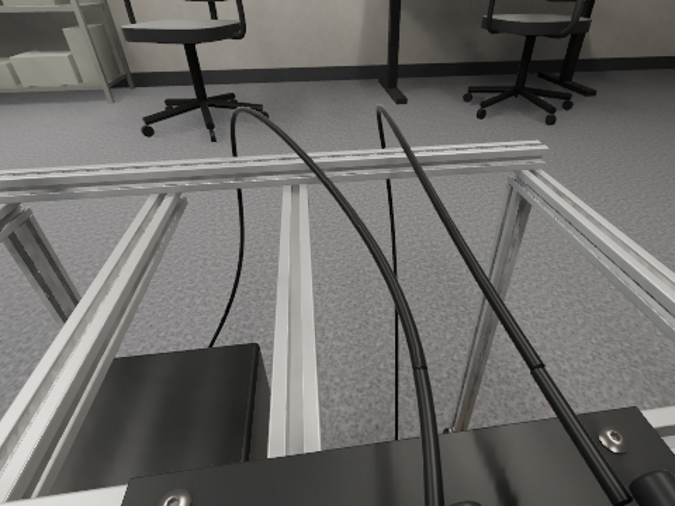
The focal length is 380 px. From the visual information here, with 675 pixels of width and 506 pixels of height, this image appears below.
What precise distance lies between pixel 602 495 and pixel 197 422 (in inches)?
12.40

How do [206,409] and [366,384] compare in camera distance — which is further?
[366,384]

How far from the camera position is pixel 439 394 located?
0.735 m

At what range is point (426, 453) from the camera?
8.5 cm

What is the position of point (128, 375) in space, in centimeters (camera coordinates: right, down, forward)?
(-19.9, 11.8, 38.3)

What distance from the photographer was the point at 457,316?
0.899 metres

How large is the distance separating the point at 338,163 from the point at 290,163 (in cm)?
3.8

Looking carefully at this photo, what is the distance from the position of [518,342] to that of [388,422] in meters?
0.654

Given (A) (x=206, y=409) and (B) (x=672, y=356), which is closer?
(A) (x=206, y=409)

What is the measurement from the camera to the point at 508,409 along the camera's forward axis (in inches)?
27.55

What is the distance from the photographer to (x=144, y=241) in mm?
263

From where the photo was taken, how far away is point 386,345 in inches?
33.16

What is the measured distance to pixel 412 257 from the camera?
3.600 ft

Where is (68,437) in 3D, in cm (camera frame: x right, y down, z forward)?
(-11.2, 7.7, 16.8)

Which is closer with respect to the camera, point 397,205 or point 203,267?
point 203,267

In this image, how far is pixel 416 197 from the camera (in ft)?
4.581

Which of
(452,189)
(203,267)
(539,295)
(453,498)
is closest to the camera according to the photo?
(453,498)

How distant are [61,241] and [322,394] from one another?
1010mm

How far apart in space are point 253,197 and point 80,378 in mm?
1303

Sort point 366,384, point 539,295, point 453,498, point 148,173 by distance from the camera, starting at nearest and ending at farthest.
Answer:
point 453,498, point 148,173, point 366,384, point 539,295

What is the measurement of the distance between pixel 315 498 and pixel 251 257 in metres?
1.054

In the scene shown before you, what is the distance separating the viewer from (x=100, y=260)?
115.3 cm

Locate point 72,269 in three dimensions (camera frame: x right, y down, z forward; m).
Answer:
(-0.736, 0.045, 1.126)
